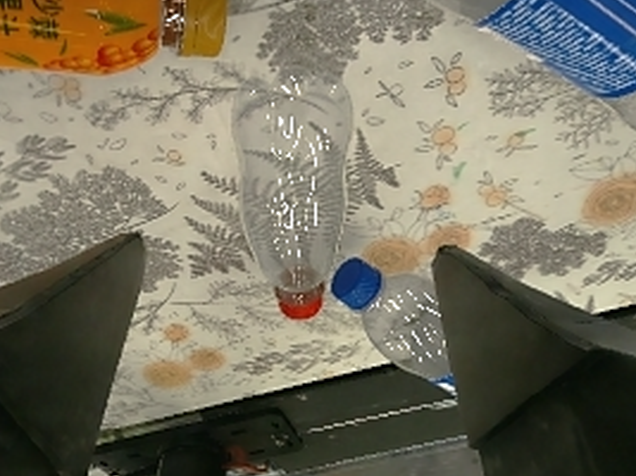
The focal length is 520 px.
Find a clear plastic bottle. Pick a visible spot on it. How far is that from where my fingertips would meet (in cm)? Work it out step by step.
Where the fingertips would meet: pixel (285, 233), depth ≈ 14.6 cm
Clear plastic bottle: pixel (291, 229), depth ≈ 25.8 cm
Forward = object depth - fingertip depth = 25.8 - 14.6 = 11.2 cm
Right of the fingertips ≈ 0.0 cm
Down from the fingertips ≈ 0.4 cm
Total distance = sqrt(forward^2 + right^2 + down^2) = sqrt(11.2^2 + 0.0^2 + 0.4^2) = 11.2 cm
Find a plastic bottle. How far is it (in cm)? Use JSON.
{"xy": [46, 15], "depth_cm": 18.8}
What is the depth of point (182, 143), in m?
0.298
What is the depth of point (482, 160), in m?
0.309
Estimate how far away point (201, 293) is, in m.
0.374
